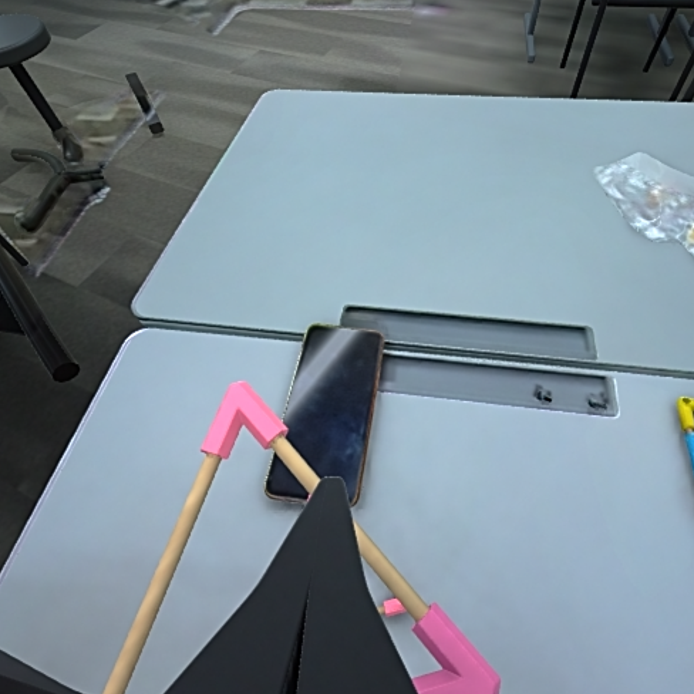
**Question:** What distance is the clear bag at (683, 206) from the camera at? I need it in cm. Reply in plain English.
**Answer:** The depth is 47.7 centimetres.

**Question:** What distance separates point (421, 165) from the camera? I need it in cm. Reply in plain English.
**Answer:** I'd estimate 57.3 centimetres.

**Question:** When you look at this photo, can you tell me which of the two, point (570, 215) or point (394, 107), is positioned farther away from the camera that took it? Reply in plain English.
**Answer:** That's point (394, 107).

**Question:** dist point (394, 107) to the clear bag at (683, 206)? I need it in cm. Reply in plain English.
**Answer:** That's roughly 41.2 centimetres.

**Question:** For my depth test, please say which of point (397, 384) and point (506, 505) is the farther object. Reply in plain English.
**Answer:** Point (397, 384) lies farther out.

**Question:** Does point (659, 377) or point (97, 359) sit farther from the camera? Reply in plain English.
**Answer:** The farther one is point (97, 359).

